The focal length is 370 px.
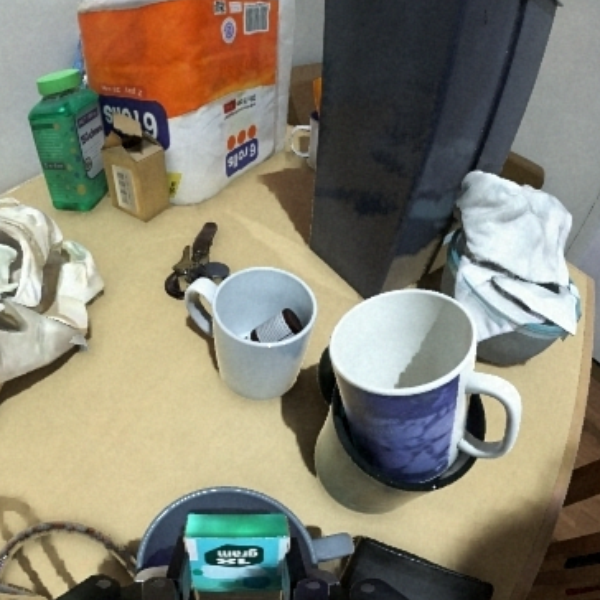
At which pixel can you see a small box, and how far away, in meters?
(256, 551), 0.130 meters

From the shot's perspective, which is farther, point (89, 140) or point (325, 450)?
point (89, 140)

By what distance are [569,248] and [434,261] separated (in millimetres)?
1115

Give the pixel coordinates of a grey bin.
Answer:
(449, 119)

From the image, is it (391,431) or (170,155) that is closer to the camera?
(391,431)

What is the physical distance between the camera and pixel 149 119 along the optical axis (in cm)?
39.1

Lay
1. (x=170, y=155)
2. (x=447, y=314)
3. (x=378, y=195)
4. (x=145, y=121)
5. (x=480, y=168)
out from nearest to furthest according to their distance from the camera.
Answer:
1. (x=447, y=314)
2. (x=378, y=195)
3. (x=480, y=168)
4. (x=145, y=121)
5. (x=170, y=155)

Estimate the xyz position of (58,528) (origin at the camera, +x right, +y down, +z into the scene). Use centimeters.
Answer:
(-16.5, 16.7, 19.0)

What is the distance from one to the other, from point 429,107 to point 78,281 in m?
0.360

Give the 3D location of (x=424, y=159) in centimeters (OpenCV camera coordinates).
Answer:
(9.7, -10.5, 26.0)

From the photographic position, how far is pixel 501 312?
293 millimetres

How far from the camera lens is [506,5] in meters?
0.190

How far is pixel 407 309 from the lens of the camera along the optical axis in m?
0.218

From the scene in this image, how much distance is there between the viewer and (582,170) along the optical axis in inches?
37.88

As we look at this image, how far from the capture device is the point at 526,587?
0.204 m

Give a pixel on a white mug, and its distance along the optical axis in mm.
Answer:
(262, 370), 262 mm

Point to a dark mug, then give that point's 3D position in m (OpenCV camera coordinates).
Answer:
(366, 492), at (0.044, 0.116, 0.205)

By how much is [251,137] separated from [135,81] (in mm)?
206

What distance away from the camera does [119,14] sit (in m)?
0.300

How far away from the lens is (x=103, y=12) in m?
0.304

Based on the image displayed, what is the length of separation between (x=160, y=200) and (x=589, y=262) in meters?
1.647

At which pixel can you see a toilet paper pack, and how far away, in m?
(175, 45), 0.327 m
